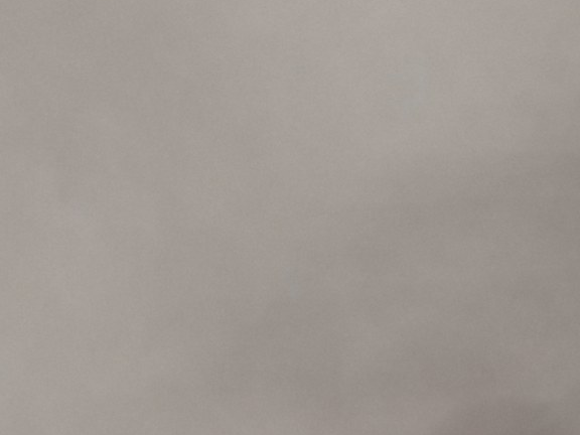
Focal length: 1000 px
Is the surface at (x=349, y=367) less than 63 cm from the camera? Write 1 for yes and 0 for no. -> 1
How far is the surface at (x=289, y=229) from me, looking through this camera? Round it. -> It's 26 cm away.
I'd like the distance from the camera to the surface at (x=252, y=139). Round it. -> Close to 26 cm.
